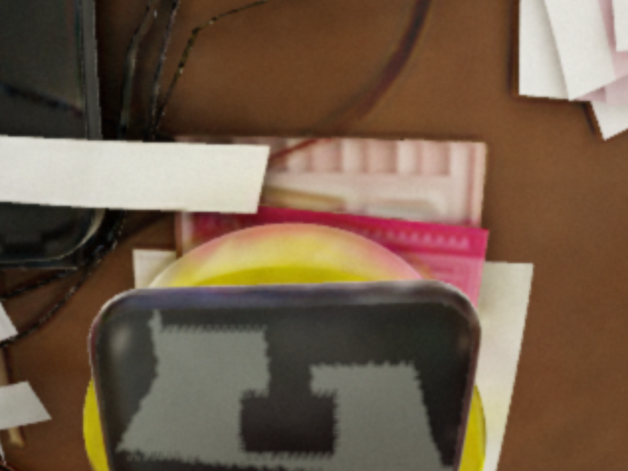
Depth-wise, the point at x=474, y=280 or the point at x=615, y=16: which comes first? the point at x=615, y=16
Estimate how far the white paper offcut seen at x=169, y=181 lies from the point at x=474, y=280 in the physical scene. approximately 11 centimeters
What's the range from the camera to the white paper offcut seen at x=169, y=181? approximately 20 centimeters
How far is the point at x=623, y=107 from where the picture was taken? approximately 21 centimeters
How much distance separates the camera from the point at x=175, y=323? approximately 12 centimeters
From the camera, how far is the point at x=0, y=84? approximately 19 centimeters
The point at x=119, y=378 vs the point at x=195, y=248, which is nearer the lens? the point at x=119, y=378
